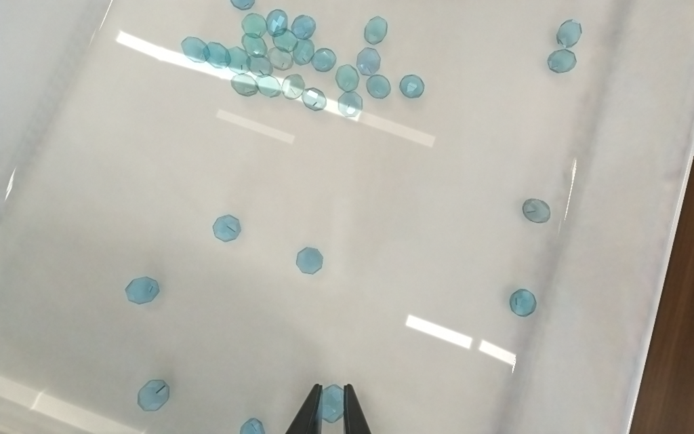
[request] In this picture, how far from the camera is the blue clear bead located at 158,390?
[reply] 4.1 in
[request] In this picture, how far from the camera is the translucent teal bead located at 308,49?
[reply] 4.6 in
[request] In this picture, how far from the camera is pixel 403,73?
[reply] 4.9 in
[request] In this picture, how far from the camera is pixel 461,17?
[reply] 5.0 in
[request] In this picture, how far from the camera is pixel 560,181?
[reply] 4.8 in
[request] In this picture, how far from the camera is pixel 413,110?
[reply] 4.9 in
